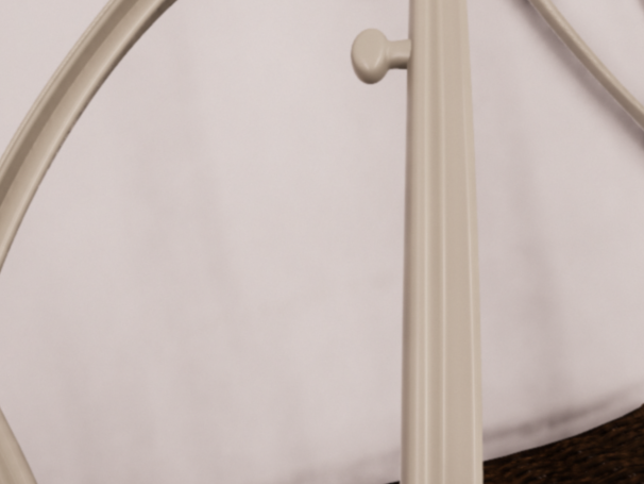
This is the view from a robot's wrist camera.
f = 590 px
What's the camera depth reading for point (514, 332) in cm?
27.1 cm
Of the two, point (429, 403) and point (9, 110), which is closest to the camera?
point (429, 403)
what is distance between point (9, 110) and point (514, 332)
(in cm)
28.4 cm
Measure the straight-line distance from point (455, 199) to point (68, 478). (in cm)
25.8 cm
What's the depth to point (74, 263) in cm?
27.1 cm
